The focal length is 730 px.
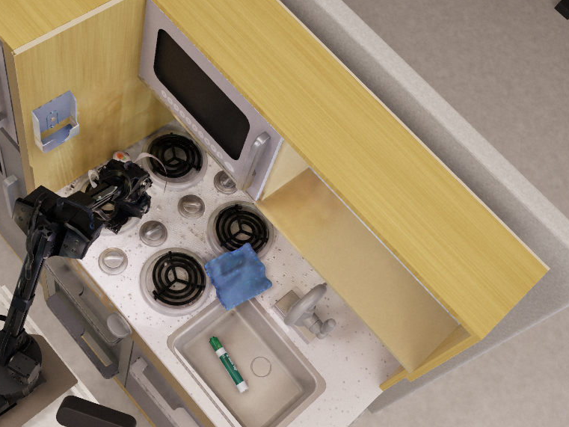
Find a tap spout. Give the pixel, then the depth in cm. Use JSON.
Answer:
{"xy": [312, 301], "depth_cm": 119.5}

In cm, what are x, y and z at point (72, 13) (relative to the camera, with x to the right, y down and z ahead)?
(-29.9, -28.3, 101.7)

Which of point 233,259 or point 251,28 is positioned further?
point 233,259

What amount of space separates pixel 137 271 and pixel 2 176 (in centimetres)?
34.3

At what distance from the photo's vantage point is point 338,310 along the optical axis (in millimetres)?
1409

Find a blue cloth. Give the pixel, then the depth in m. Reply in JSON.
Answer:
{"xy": [232, 276], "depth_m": 1.368}

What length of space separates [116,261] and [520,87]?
1813mm

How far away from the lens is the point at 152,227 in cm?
137.9

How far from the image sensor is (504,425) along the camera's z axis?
204.2cm

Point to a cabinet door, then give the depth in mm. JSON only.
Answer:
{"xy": [141, 375], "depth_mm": 1393}

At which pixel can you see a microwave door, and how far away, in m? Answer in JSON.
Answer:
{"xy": [244, 129], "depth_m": 1.106}

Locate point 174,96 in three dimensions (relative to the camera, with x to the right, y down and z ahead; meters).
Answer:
(-0.182, -0.193, 1.199)

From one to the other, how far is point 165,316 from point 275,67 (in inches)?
20.50

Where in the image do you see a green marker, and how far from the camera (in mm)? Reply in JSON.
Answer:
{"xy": [227, 366], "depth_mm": 1360}

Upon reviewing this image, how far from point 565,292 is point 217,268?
0.605m

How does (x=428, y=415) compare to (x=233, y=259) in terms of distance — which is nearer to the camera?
(x=233, y=259)

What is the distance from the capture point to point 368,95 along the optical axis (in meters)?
1.077

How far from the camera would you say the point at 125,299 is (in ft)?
4.320

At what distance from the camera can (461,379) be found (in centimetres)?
207.2

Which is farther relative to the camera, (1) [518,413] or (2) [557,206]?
(2) [557,206]

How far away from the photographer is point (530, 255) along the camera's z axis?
40.16 inches

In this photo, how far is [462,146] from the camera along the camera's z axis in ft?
3.694
